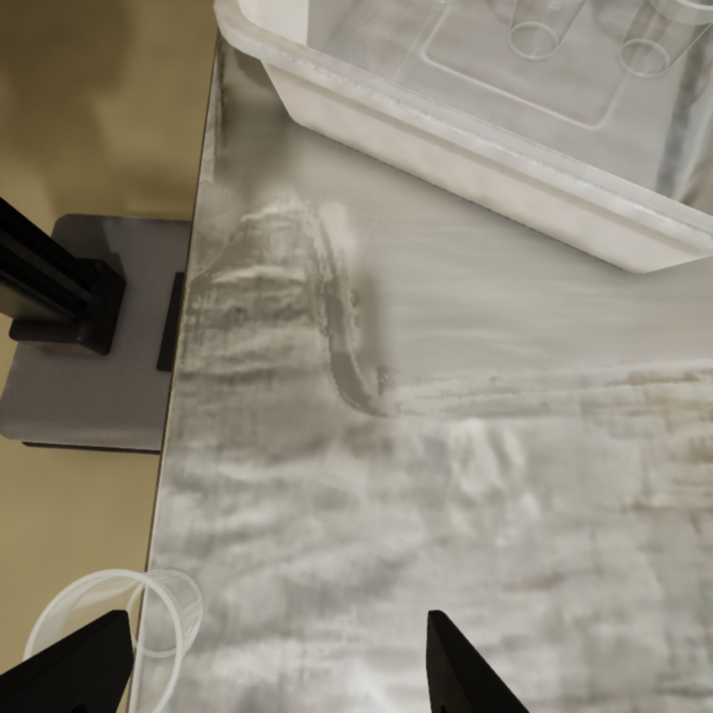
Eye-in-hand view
Aligning the fingers with the point at (596,243), as seen in the wrist camera, takes a vertical move of 3 in up.
The point at (295,65) lies roughly 8 in from the fingertips.
The side-to-side move that centers the gripper on the point at (710,109) is 8 in right.
Along the gripper's pointing direction, the point at (710,109) lies ahead of the fingertips by 7 in.
Projected onto the approach axis, the distance from the fingertips to the point at (596,243) comes to 5 in.
The point at (596,243) lies to the gripper's right.
